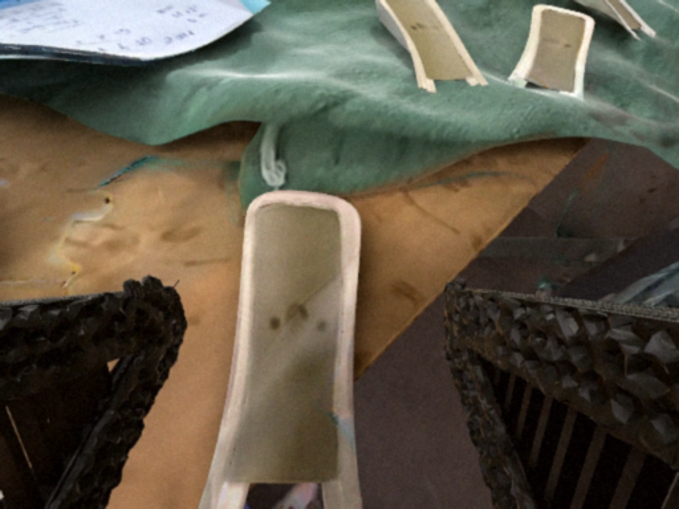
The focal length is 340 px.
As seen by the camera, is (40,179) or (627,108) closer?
(40,179)

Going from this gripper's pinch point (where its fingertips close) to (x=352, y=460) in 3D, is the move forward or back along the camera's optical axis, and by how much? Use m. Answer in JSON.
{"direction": "forward", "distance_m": 0.021}

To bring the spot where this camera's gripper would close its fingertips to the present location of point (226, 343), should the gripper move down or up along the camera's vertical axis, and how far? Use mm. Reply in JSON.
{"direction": "down", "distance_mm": 20}

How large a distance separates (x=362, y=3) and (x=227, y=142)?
197 millimetres

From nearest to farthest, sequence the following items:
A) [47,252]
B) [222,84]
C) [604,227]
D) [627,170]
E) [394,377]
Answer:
[47,252], [222,84], [394,377], [627,170], [604,227]

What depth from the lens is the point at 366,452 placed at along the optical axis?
740mm

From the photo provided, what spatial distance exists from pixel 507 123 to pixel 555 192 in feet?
3.60

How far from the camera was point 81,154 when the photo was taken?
168 millimetres

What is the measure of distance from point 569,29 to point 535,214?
3.424ft

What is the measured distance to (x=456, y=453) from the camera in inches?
30.07

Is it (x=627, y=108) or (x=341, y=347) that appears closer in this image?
(x=341, y=347)

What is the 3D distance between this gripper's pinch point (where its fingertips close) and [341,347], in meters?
0.04

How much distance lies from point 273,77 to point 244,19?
0.06 meters

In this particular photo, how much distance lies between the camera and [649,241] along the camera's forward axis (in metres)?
0.51

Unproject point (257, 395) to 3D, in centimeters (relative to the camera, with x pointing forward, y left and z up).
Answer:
(11.6, 2.8, -4.9)

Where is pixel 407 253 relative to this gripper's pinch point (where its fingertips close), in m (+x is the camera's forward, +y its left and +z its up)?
(0.073, -0.041, 0.015)

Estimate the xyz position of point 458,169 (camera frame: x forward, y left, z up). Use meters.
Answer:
(0.201, -0.071, 0.051)

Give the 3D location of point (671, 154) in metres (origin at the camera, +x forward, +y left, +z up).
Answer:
(0.220, -0.217, 0.065)

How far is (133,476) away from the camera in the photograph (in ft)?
0.35

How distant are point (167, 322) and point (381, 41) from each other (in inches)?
10.15

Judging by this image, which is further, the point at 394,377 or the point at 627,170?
the point at 627,170

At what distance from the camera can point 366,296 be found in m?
0.15

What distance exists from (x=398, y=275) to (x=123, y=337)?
11.5cm

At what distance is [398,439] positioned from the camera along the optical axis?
2.499 feet

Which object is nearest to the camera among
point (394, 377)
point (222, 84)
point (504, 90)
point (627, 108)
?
point (222, 84)

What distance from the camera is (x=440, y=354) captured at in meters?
0.88

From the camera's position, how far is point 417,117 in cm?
18.0
